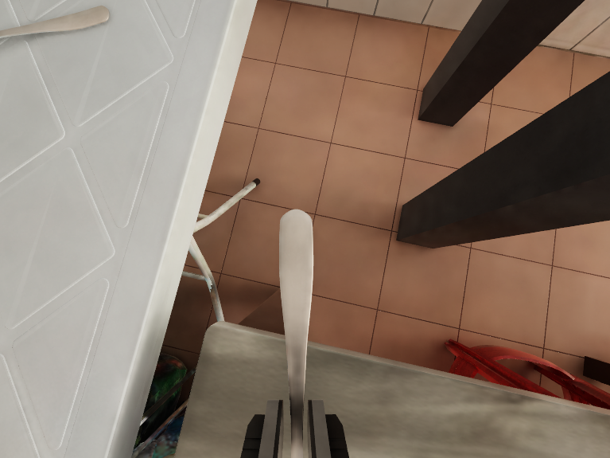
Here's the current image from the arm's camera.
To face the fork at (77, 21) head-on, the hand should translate 19.5 cm left and 24.6 cm up.
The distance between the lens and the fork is 22.4 cm.
